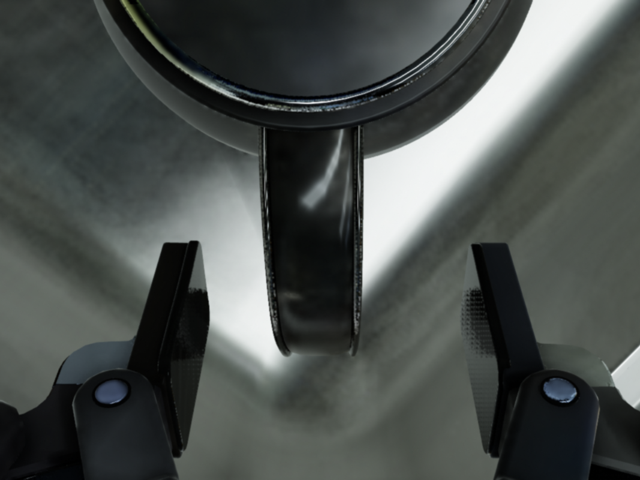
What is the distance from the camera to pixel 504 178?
34.8 centimetres

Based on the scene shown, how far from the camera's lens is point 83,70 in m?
0.34

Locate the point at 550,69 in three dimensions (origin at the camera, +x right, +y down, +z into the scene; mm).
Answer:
(97, -72, 339)

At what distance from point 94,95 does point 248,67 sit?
21.4 centimetres

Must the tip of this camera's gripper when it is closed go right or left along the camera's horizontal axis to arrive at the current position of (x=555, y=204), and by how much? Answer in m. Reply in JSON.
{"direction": "right", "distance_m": 0.095}

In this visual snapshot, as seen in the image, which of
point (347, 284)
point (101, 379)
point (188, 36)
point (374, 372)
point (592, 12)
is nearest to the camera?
point (101, 379)

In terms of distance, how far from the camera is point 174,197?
355mm

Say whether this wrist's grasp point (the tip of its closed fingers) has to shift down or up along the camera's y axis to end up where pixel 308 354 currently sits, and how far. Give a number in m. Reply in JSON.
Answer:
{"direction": "down", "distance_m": 0.026}

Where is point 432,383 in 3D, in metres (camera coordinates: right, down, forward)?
(0.046, 0.059, 0.334)

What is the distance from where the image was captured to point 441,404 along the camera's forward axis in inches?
12.53

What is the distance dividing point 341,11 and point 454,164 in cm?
21.4

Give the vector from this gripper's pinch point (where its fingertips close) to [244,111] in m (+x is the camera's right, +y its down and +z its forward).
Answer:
(-0.018, -0.030, -0.009)

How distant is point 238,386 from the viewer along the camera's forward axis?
36.0cm

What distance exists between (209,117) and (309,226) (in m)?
0.04

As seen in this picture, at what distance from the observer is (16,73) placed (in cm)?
34.0

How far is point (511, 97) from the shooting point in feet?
1.12

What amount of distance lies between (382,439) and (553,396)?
227 mm

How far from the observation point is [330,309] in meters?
0.18

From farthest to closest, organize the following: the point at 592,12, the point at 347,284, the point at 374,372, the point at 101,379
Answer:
the point at 374,372, the point at 592,12, the point at 347,284, the point at 101,379

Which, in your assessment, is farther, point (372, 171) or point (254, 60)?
point (372, 171)

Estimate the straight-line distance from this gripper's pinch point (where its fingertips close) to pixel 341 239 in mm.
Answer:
7

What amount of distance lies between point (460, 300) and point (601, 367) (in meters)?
0.22

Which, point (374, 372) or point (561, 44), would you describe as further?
point (374, 372)

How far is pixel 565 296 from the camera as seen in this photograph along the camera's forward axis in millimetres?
293

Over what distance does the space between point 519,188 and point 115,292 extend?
179 millimetres

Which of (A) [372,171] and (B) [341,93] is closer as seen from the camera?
(B) [341,93]

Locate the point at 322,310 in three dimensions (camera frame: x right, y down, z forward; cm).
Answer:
(0.1, 1.6, 18.5)
